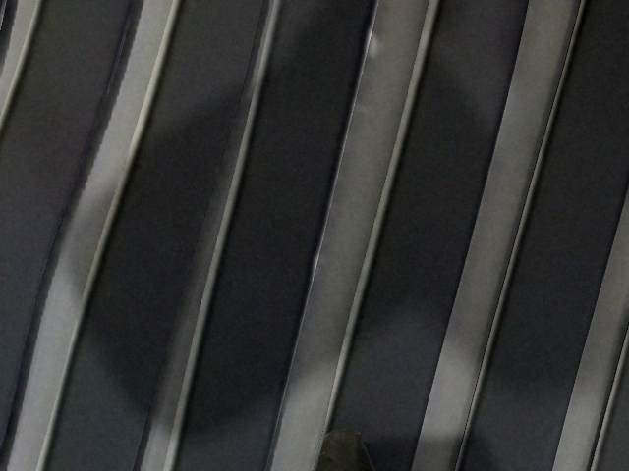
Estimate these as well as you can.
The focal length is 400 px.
Relative move from jaws to point (107, 314)? No need to be exact. Reply in plain English.
Answer:
The move is 6 centimeters to the left, 2 centimeters up and 3 centimeters forward.
my fingertips and point (553, 443), less than 3 centimeters apart? (yes/no)
Answer:
No
How far past the fingertips, in the pointing direction, is point (56, 292)? No need to be exact. Reply in plain English.
Answer:
Roughly 3 centimeters.
Q: lateral offset of point (56, 292) from the end effector's fingertips. No need to be exact. Reply in plain English.
Answer:
Maybe 8 centimeters to the left.
